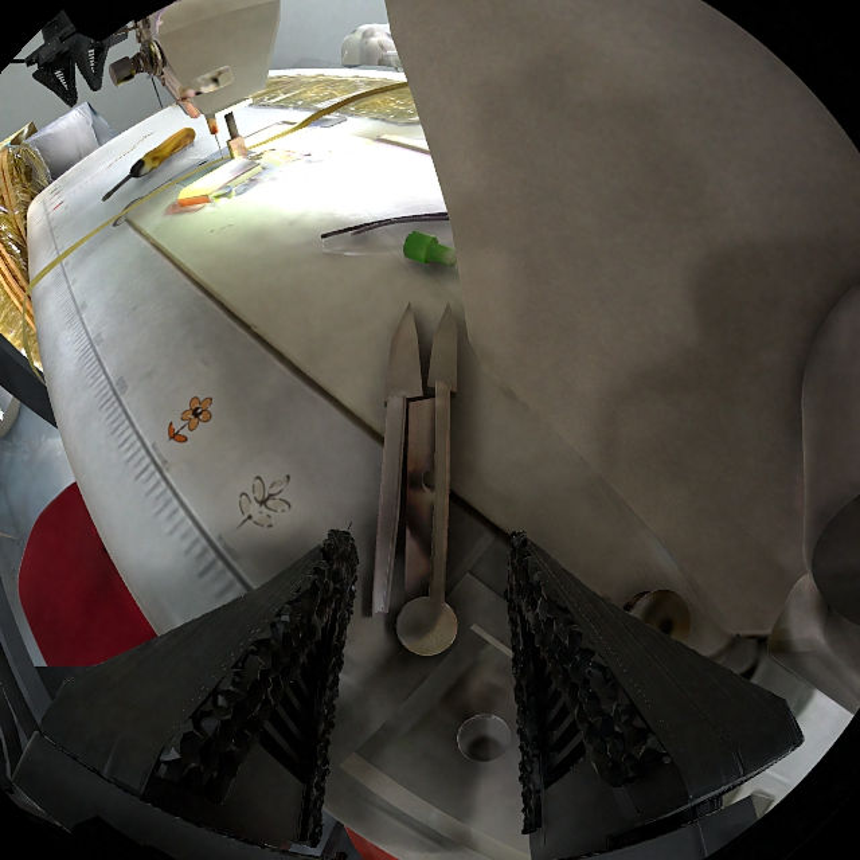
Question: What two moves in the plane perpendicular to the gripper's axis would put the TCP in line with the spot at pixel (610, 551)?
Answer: 57mm right, 11mm down

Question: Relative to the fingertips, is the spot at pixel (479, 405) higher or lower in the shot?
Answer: higher

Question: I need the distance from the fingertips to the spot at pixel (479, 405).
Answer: 56mm

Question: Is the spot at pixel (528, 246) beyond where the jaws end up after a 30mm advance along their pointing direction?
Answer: no

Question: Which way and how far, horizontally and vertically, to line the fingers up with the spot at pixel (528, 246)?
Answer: 22mm right, 75mm up

